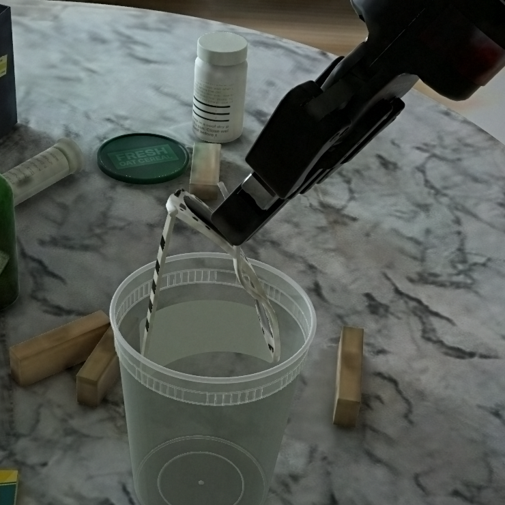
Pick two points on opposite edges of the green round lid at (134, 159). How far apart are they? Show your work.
True size ≈ 8.4 cm
Edges: (97, 159), (188, 159)
Size in the image = 188 − 97 = 91 px
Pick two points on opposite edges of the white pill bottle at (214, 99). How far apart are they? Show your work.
True size ≈ 4.9 cm
Edges: (193, 98), (244, 101)
Size in the image = √((244 − 193)² + (101 − 98)²) = 51 px
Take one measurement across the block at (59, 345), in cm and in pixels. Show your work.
True size ≈ 2.9 cm
Edges: (53, 329), (68, 367)
Size in the image = √((68 − 53)² + (367 − 329)²) = 41 px
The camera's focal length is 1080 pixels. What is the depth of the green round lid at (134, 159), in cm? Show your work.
Distance = focal length × true size ÷ size in the image = 1080 × 8.4 ÷ 91 = 99.7 cm
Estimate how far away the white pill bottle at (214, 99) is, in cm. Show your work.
Distance = focal length × true size ÷ size in the image = 1080 × 4.9 ÷ 51 = 103.8 cm
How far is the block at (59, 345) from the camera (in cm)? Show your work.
Distance = focal length × true size ÷ size in the image = 1080 × 2.9 ÷ 41 = 76.4 cm
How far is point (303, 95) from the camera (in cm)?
46.2
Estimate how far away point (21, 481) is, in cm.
67.0
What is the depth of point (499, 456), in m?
0.706
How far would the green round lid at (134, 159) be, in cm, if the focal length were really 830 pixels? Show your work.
Distance = focal length × true size ÷ size in the image = 830 × 8.4 ÷ 91 = 76.6 cm
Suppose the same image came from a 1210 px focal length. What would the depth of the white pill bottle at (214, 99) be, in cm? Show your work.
Distance = focal length × true size ÷ size in the image = 1210 × 4.9 ÷ 51 = 116.3 cm
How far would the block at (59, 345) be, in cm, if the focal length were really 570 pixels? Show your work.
Distance = focal length × true size ÷ size in the image = 570 × 2.9 ÷ 41 = 40.3 cm
